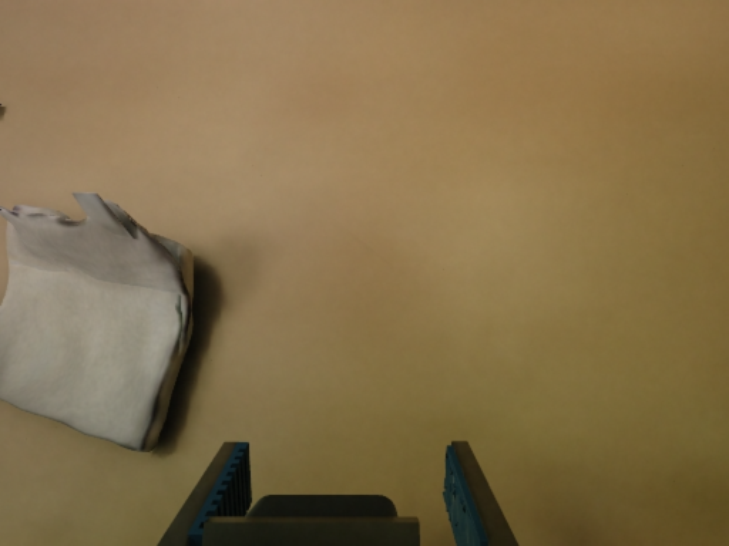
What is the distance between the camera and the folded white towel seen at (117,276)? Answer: 25.9 cm
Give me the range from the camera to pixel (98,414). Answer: 25.3 cm
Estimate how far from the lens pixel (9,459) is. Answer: 27.6 cm
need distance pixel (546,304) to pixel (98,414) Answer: 29.4 cm
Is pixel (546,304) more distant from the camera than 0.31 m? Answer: no
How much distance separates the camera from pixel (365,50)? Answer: 29.3 cm
